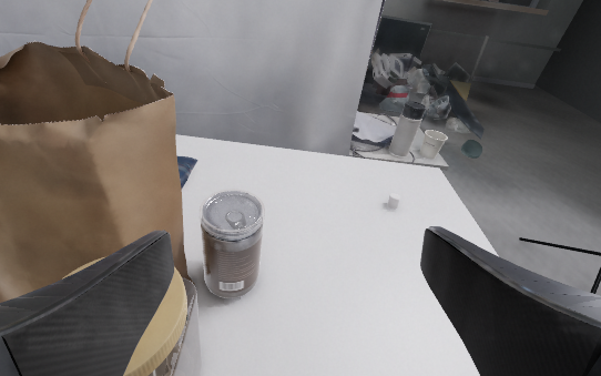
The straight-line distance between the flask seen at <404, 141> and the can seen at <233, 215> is 0.82 m.
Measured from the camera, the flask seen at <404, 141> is 1.00 m away.
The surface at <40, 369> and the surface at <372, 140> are 1.04 m apart.
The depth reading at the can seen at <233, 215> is 0.32 m.
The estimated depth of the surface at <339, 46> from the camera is 0.79 m.
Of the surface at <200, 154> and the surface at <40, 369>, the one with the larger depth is the surface at <200, 154>.
